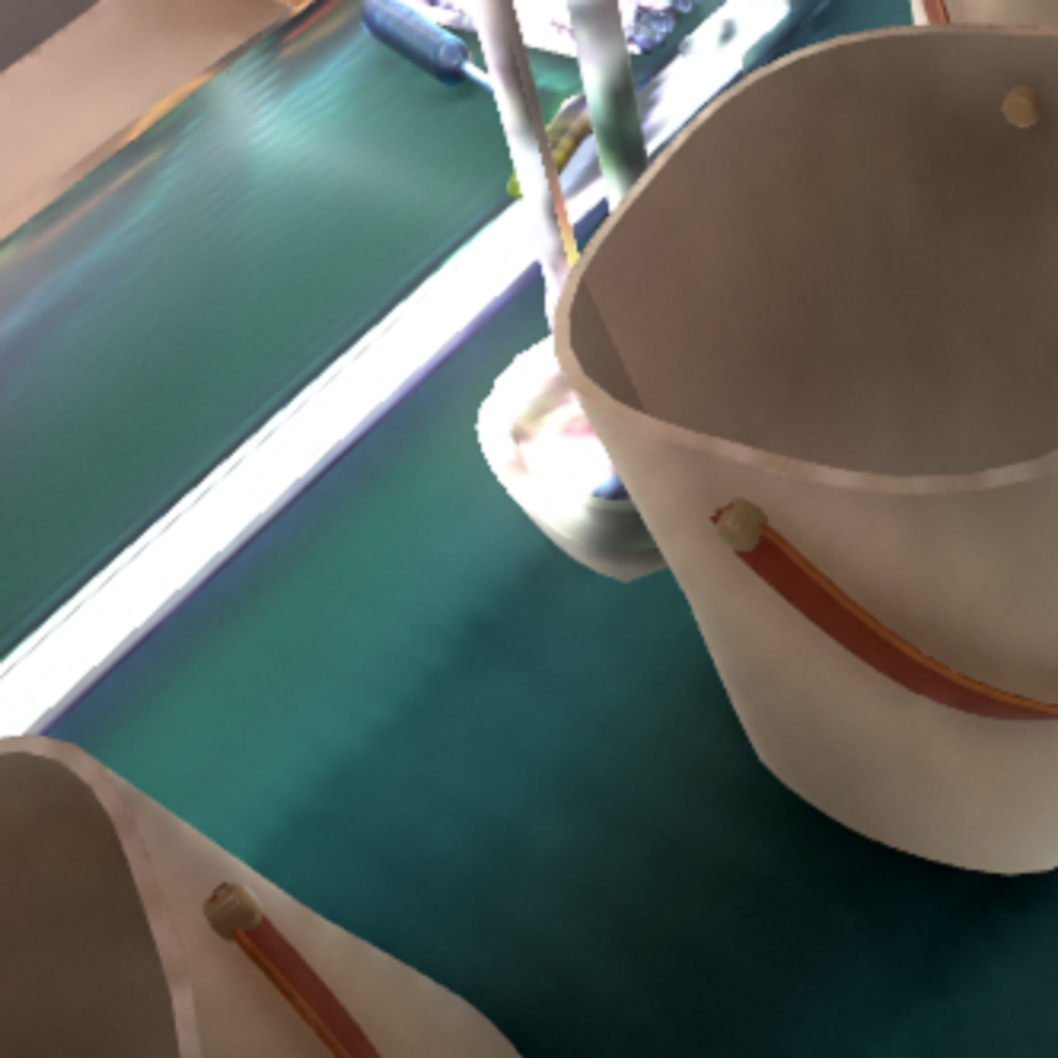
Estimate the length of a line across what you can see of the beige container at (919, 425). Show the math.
True size ≈ 16.9 cm
Opposite edges: (919, 856), (927, 25)
Size in the image = √((927 − 919)² + (856 − 25)²) = 831 px
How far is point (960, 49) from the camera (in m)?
0.198
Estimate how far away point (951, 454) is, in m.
0.290
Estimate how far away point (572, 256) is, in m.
0.311
